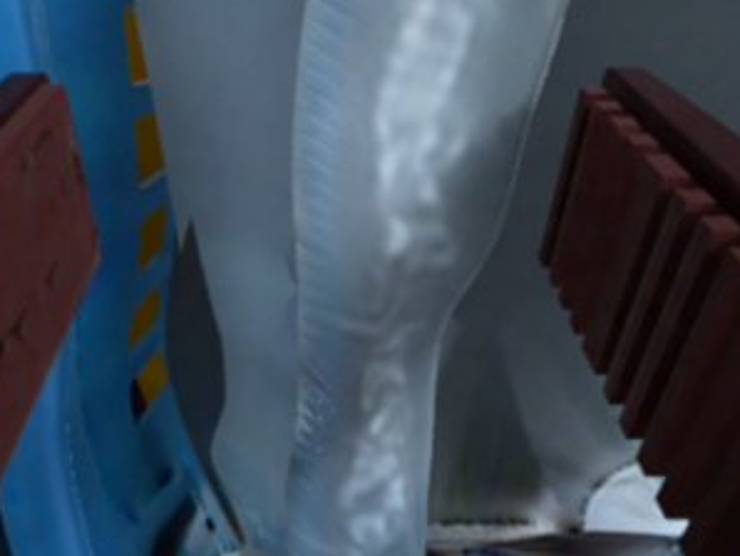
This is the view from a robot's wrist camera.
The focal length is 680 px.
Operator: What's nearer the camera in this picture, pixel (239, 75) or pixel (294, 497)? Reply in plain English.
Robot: Going with pixel (294, 497).
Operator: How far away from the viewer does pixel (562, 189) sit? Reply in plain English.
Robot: About 3.0 in from the camera.
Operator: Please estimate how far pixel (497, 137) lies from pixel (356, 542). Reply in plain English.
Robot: It comes to 2.2 in.
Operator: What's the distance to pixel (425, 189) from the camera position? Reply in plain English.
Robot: Estimated at 3.0 in.
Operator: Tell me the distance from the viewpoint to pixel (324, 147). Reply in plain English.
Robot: Estimated at 2.9 in.
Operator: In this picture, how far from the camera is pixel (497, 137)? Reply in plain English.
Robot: That's 3.1 in.
